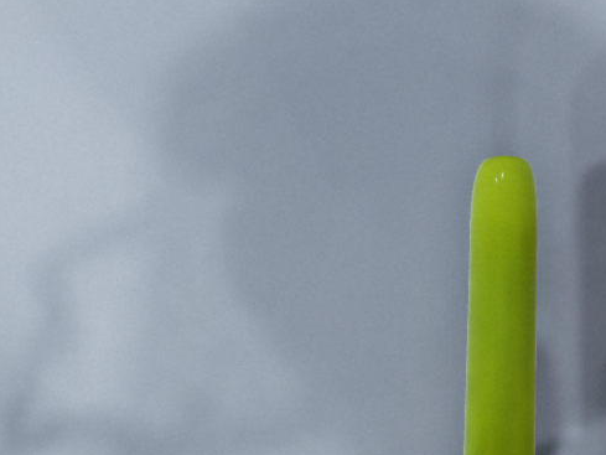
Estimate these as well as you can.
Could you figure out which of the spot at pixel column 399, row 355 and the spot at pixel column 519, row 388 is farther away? The spot at pixel column 399, row 355.
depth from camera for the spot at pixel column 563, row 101 209 mm.
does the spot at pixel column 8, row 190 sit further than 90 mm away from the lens Yes.
